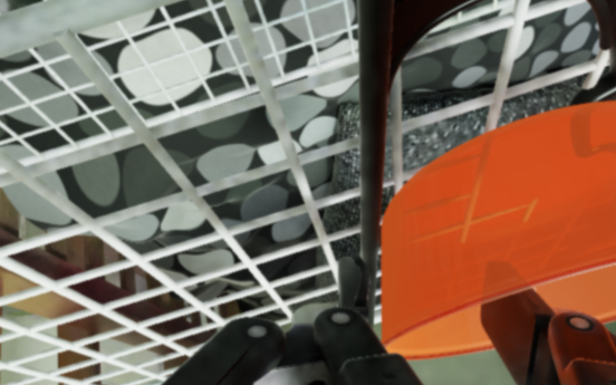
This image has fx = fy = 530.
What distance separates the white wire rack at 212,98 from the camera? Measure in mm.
About 387 mm.
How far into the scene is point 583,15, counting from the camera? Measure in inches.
About 27.2 in.
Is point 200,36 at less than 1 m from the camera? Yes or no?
Yes.
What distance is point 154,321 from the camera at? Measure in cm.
About 20.8 cm.
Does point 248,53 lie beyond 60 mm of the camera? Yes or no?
Yes.
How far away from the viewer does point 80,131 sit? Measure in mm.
About 629 mm.
